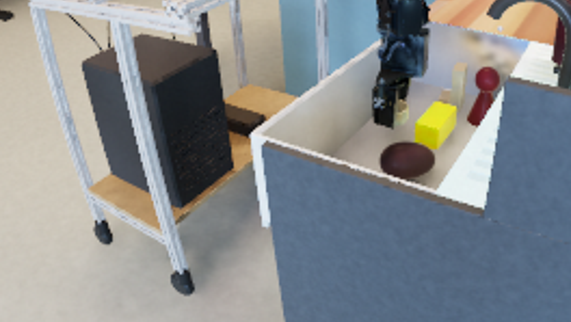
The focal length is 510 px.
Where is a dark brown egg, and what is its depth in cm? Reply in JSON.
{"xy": [399, 154], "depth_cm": 49.4}
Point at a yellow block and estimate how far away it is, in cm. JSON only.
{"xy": [437, 117], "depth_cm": 56.8}
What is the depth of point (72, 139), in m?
0.91
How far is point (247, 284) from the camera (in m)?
0.97
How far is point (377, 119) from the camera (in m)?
0.56
